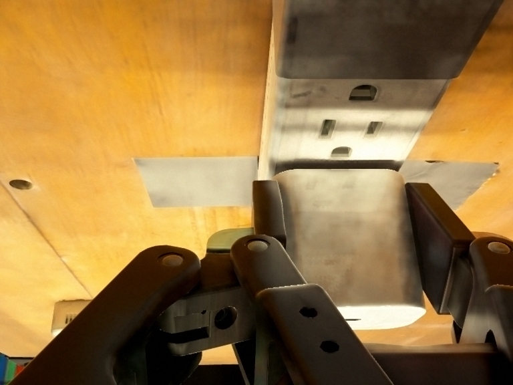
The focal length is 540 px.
Prompt: Looking down the gripper's axis, how far ahead of the tips is the duct tape at pixel [195, 183]? Reply in plain English.
Response: 6.5 centimeters.

Prompt: Lateral shift needed to align the end effector with the duct tape at pixel [195, 183]? Reply in plain English.
Response: Maybe 4.9 centimeters left.

